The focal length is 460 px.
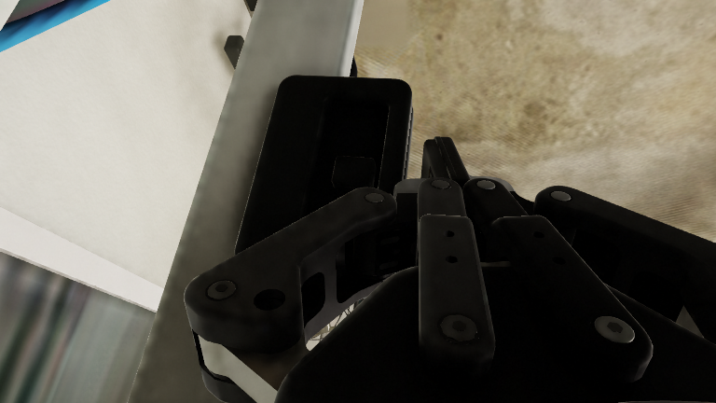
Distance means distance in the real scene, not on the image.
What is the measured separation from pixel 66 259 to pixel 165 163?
376 millimetres

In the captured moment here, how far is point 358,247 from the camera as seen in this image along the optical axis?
0.401 ft

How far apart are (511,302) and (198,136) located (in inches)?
52.80

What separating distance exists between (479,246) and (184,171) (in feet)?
4.099

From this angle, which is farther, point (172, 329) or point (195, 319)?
point (172, 329)

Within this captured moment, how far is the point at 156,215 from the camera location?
115.1 cm

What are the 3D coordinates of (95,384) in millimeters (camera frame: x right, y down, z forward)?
(-578, 404, 1004)

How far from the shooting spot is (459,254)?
9.0cm

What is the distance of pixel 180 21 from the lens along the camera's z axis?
3.884 feet

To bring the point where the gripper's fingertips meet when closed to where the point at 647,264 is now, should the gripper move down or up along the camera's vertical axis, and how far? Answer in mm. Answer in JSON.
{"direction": "down", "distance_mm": 29}

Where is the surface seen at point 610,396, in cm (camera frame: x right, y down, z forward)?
(3.9, 3.0, 7.0)

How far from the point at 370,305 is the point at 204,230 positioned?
10.4 cm

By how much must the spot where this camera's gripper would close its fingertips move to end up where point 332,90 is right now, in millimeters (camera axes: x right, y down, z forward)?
(-39, -28, 8)

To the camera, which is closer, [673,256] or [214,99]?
[673,256]

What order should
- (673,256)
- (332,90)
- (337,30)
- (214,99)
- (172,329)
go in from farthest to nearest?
(214,99)
(337,30)
(332,90)
(172,329)
(673,256)

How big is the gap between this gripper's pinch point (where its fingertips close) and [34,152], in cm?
85.8

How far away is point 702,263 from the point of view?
0.095 meters

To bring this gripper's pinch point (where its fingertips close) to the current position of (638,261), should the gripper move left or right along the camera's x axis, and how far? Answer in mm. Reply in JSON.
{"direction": "right", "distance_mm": 36}

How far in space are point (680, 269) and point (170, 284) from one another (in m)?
0.153

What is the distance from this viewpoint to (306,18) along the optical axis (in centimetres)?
21.3

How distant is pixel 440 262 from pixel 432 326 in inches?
0.68

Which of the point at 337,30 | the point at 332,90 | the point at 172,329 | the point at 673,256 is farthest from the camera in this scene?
the point at 337,30

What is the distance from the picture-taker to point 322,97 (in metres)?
0.178

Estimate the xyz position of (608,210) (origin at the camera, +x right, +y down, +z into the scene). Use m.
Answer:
(0.062, 0.002, 0.113)

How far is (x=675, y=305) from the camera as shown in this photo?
112 mm

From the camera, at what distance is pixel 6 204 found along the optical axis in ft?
2.445

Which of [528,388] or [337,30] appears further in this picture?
[337,30]
